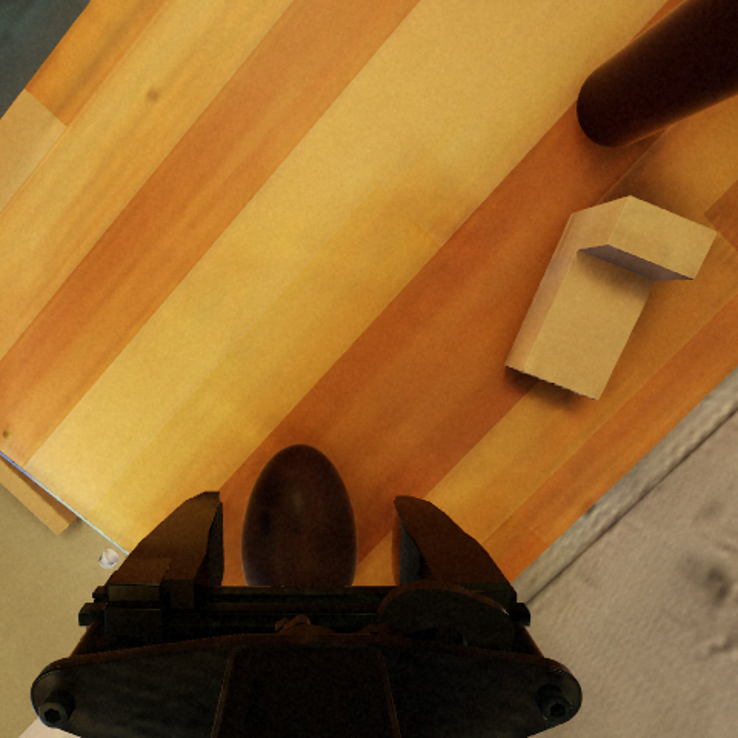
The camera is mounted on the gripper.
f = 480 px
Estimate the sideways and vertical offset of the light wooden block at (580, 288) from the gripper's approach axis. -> right 8.7 cm, up 7.7 cm
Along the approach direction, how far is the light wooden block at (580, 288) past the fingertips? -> approximately 1.1 cm
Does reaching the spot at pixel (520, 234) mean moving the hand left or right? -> right
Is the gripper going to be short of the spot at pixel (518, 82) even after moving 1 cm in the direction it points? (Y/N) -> Y
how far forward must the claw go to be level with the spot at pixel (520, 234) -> approximately 2.7 cm
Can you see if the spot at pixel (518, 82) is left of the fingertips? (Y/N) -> N
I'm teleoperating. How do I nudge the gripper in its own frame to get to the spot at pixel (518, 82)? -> right 7.0 cm, up 14.5 cm, forward 2.6 cm
